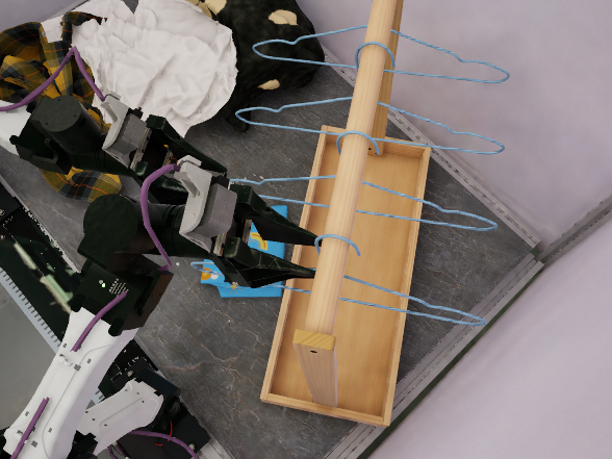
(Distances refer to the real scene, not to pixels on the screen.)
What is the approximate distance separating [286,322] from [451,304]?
1.070 feet

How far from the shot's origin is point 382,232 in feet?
3.973

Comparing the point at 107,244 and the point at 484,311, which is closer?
the point at 107,244

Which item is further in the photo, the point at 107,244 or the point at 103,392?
the point at 103,392

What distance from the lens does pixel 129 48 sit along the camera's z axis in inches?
48.52

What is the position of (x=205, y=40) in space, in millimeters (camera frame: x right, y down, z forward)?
(-207, -390, 1225)

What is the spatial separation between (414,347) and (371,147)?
0.418 m

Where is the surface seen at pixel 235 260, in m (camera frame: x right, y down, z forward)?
(-0.072, 0.032, 0.607)

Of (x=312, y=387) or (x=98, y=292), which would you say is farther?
(x=312, y=387)

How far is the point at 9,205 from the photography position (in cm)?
122.2

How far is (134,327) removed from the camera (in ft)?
2.193

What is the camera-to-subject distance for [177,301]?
1.165 meters

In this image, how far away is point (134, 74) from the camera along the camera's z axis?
121.3 cm

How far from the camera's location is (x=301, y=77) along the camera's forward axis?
128.7cm

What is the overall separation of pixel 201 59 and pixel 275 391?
0.674 m

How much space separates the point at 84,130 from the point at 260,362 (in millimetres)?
548

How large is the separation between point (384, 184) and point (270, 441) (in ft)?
1.841

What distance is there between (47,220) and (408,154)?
2.511 ft

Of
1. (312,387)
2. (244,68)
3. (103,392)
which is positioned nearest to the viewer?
(312,387)

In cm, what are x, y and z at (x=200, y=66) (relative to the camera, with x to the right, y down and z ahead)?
(-21.5, -33.3, 121.3)

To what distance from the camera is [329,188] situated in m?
1.246

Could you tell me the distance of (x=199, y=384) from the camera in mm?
1107

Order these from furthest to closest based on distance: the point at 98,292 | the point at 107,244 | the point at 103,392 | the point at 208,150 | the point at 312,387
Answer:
the point at 208,150 > the point at 103,392 > the point at 312,387 > the point at 98,292 > the point at 107,244
